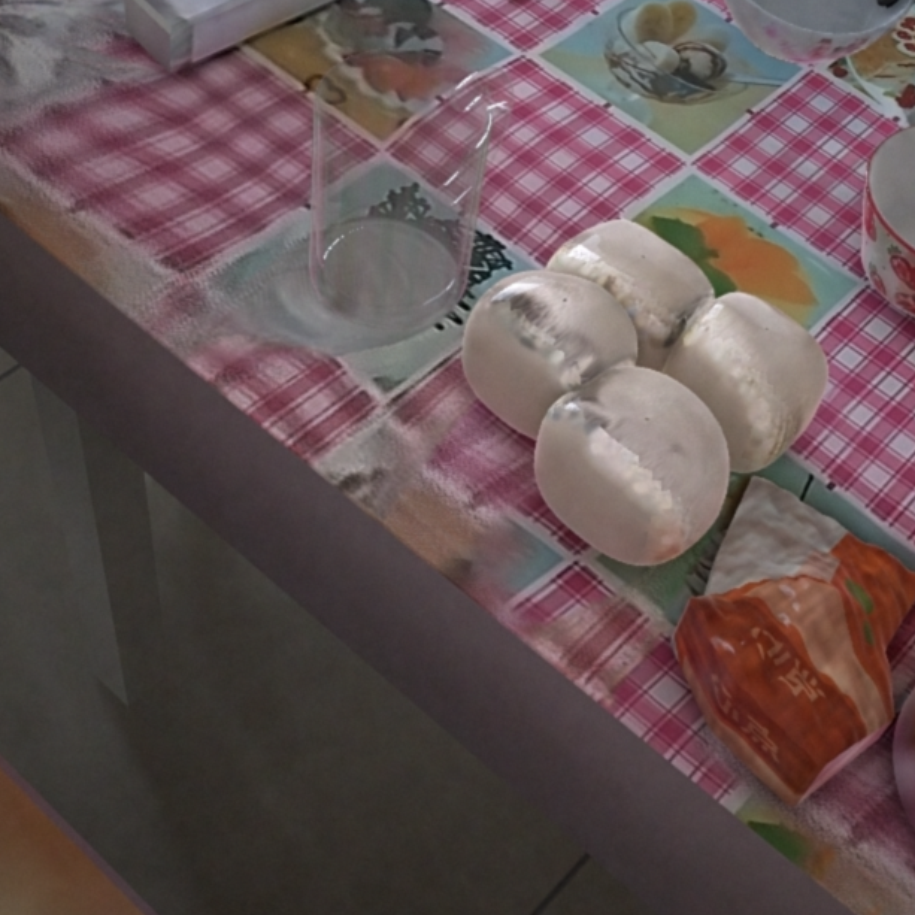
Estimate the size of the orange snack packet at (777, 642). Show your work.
Real size ≈ 9.9 cm
Edges: (689, 597), (892, 701)
Size in pixels = √((892 - 689)² + (701 - 597)²) = 228 px
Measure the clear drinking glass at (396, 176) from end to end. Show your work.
Real size ≈ 13.7 cm
Edges: (364, 326), (424, 52)
Size in pixels = √((424 - 364)² + (326 - 52)²) = 280 px
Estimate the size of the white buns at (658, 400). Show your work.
Real size ≈ 13.4 cm
Edges: (527, 271), (730, 471)
Size in pixels = √((730 - 527)² + (471 - 271)²) = 285 px
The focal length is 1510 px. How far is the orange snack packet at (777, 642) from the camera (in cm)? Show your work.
Depth = focal length · real size / size in pixels = 1510 · 9.9 / 228 = 65.6 cm
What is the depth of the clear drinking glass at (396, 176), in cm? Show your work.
Depth = focal length · real size / size in pixels = 1510 · 13.7 / 280 = 73.9 cm
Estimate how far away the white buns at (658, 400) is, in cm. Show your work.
Depth = focal length · real size / size in pixels = 1510 · 13.4 / 285 = 71.0 cm
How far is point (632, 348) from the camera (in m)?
0.70
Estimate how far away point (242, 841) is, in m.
1.36
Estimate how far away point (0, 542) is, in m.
1.51
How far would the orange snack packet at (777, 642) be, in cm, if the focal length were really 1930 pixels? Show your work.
Depth = focal length · real size / size in pixels = 1930 · 9.9 / 228 = 83.8 cm
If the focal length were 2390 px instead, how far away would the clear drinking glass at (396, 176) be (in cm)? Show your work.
Depth = focal length · real size / size in pixels = 2390 · 13.7 / 280 = 116.9 cm
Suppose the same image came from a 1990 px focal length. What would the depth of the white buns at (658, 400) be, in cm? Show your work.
Depth = focal length · real size / size in pixels = 1990 · 13.4 / 285 = 93.6 cm
